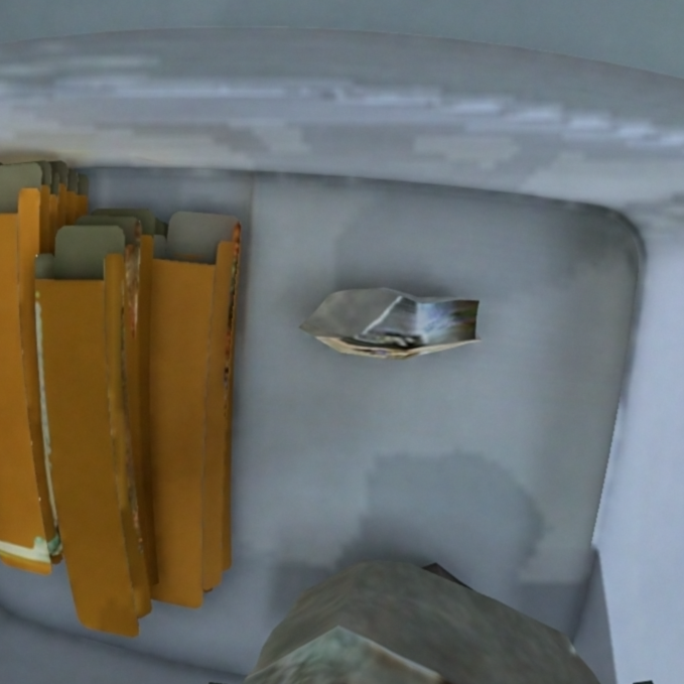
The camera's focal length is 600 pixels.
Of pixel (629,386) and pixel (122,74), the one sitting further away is pixel (629,386).
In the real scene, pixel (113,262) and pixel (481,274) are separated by 11.5 cm, point to point.
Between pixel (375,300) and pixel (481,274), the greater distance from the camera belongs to pixel (481,274).
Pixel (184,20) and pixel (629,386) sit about 20.5 cm from each other.
